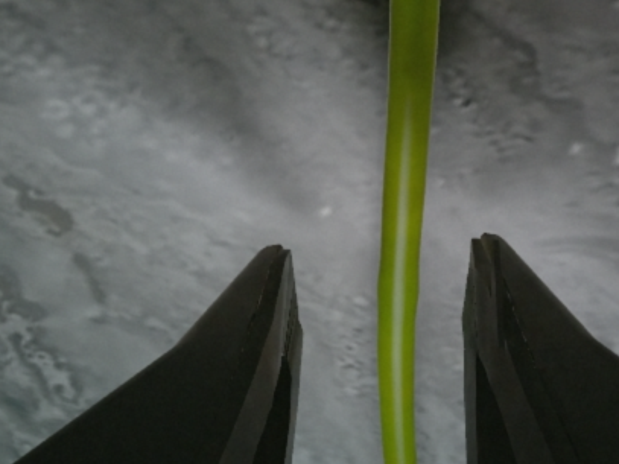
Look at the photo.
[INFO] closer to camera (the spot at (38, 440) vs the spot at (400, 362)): the spot at (400, 362)
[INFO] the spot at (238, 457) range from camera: 0.07 m
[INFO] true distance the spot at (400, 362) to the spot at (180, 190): 0.04 m
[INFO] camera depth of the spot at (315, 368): 0.14 m
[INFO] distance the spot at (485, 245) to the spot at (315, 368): 0.05 m
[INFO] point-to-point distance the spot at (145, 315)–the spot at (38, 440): 0.04 m
